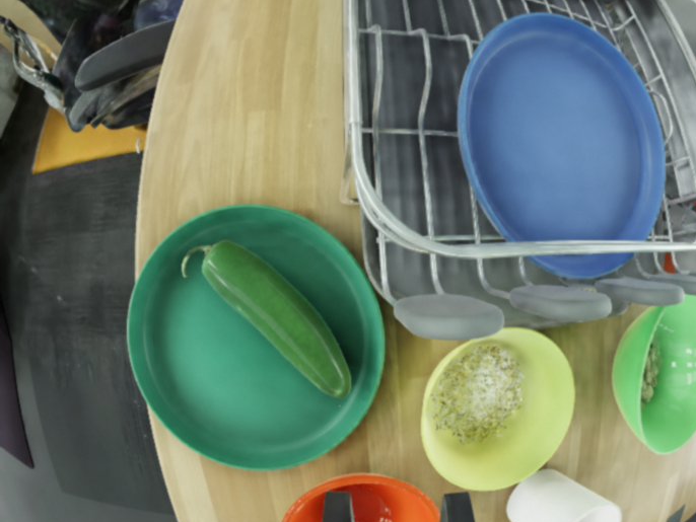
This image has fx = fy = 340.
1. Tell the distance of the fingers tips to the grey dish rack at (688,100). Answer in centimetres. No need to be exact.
About 39 cm.
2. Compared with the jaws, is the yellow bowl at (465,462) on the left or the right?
Looks like right.
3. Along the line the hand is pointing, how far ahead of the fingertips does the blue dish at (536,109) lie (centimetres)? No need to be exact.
Approximately 15 cm.
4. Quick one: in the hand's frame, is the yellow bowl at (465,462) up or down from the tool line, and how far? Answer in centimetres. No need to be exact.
The TCP, moving up or down in the end effector's frame to center on the yellow bowl at (465,462), needs to go 10 cm down.
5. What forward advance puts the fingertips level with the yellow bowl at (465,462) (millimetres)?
The yellow bowl at (465,462) is 127 mm ahead.
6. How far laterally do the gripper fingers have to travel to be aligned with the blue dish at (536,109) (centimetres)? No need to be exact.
Approximately 9 cm to the right.
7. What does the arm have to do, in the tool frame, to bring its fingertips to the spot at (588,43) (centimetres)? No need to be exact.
Using the gripper's own axes, the move from the fingertips to the spot at (588,43) is 15 cm to the right, 21 cm up and 16 cm forward.
